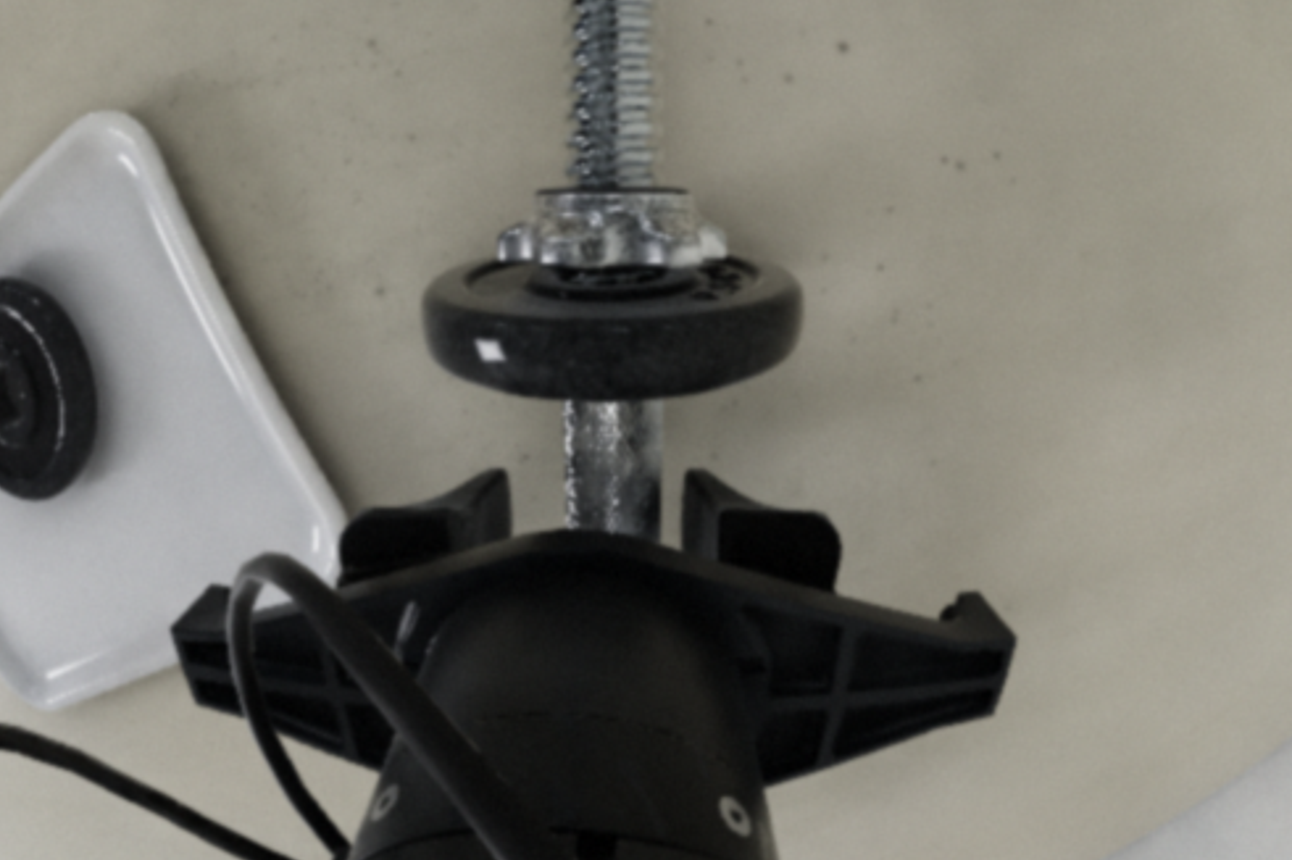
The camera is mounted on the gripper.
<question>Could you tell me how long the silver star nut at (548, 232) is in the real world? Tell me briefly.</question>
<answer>About 51 mm.</answer>
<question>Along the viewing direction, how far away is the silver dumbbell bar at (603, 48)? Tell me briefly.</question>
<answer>Close to 144 mm.</answer>
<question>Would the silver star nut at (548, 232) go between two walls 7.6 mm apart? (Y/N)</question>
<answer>N</answer>
